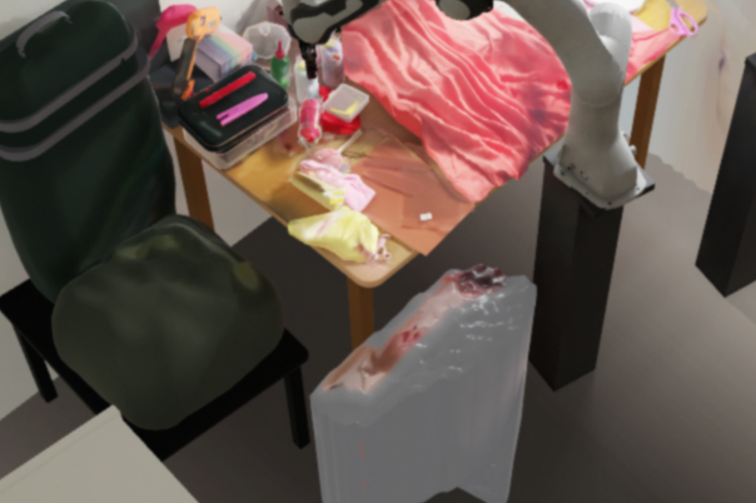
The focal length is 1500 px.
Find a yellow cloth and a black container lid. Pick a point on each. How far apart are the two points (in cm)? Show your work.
Yellow cloth: pixel (337, 227), depth ≈ 337.3 cm
Black container lid: pixel (253, 119), depth ≈ 346.5 cm
Difference across the image ≈ 33.1 cm
Depth difference = 346.5 − 337.3 = 9.2 cm
Distance = √(difference across the image² + depth difference²) = √(33.1² + 9.2²) = 34.4 cm
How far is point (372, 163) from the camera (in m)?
3.528
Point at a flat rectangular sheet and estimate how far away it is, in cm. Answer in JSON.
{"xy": [433, 194], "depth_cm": 348.7}
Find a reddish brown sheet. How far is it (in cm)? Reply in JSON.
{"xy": [384, 168], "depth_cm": 352.2}
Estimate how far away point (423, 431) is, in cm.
358.3
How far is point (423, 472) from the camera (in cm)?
375.3
